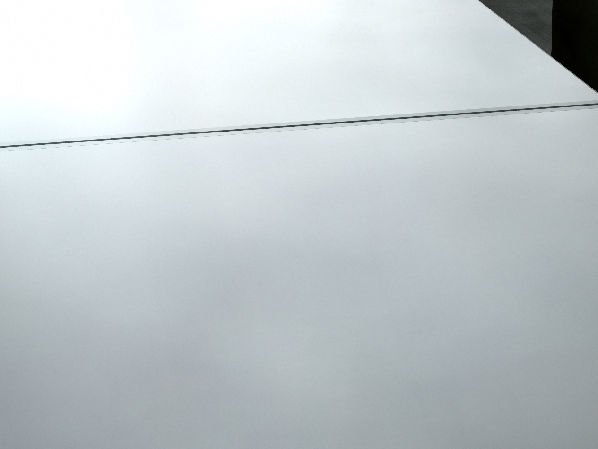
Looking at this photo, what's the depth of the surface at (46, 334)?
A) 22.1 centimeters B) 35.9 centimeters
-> B
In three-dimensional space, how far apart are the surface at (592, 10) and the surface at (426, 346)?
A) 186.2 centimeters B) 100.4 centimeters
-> B
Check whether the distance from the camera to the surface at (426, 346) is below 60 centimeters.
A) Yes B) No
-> A
